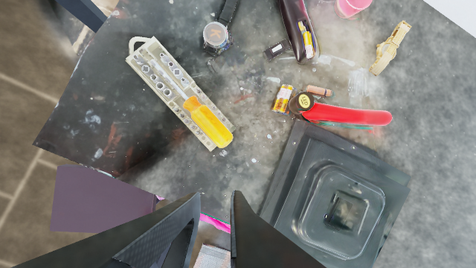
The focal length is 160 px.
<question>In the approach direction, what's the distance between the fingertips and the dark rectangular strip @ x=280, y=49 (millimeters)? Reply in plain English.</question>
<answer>Roughly 237 mm ahead of the tips.</answer>
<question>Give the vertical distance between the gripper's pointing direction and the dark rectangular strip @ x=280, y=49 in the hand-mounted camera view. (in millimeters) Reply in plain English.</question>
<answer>The dark rectangular strip @ x=280, y=49 is 143 mm up.</answer>
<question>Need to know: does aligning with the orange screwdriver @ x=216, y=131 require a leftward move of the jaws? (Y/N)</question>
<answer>Y</answer>
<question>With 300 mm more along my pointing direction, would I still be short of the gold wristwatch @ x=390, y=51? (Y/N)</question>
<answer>N</answer>
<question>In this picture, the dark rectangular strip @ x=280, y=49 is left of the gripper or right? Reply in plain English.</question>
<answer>Right, that's it.</answer>
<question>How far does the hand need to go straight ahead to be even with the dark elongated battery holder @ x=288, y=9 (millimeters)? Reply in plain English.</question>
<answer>Still 235 mm.</answer>
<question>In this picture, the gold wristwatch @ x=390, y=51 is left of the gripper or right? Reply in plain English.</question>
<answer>The answer is right.</answer>
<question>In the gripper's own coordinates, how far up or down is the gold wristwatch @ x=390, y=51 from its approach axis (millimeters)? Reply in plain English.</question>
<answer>Move the gripper 138 mm up.</answer>
